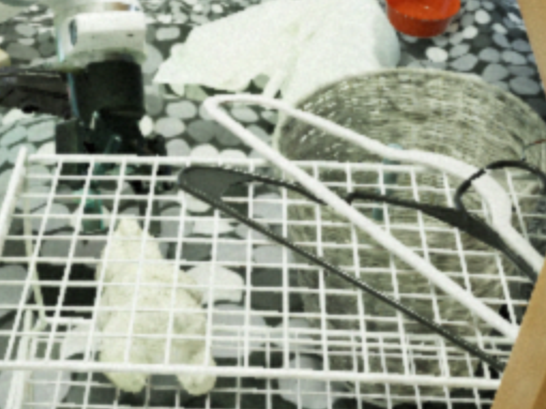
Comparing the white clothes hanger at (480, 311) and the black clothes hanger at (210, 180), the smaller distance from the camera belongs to the white clothes hanger.
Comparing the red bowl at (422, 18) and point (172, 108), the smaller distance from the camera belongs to point (172, 108).
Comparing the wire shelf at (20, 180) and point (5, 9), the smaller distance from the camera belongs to the wire shelf at (20, 180).
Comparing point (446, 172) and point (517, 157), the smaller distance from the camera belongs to point (446, 172).
